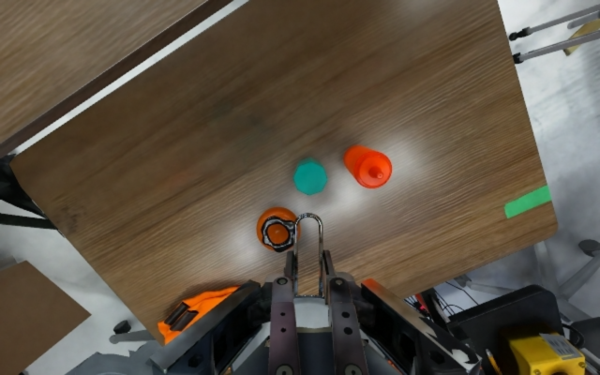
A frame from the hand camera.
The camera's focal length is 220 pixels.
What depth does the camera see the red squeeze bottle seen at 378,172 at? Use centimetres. About 18.4 cm from the camera.
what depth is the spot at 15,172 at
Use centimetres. Looks like 30.0 cm.
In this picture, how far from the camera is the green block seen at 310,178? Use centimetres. 25.8 cm from the camera.
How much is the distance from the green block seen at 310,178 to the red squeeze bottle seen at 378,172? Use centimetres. My estimate is 9.0 cm.
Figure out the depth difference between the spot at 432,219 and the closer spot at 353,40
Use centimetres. That's about 5.6 cm.
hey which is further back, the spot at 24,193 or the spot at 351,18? The spot at 24,193 is the more distant one.
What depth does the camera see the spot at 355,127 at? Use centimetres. Maybe 28.2 cm.
